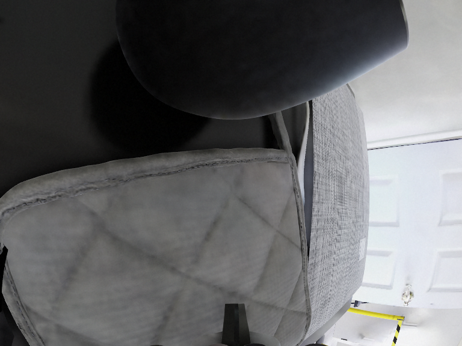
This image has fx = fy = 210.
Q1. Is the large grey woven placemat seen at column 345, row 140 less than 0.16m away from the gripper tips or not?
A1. no

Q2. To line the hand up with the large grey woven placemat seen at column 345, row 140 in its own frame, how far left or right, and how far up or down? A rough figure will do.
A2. right: 0.19m; up: 0.16m

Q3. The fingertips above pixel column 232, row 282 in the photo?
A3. no

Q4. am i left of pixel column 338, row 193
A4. yes

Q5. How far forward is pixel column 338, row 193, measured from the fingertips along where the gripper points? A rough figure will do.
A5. 0.16m

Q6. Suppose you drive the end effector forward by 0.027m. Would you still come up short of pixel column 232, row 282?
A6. no

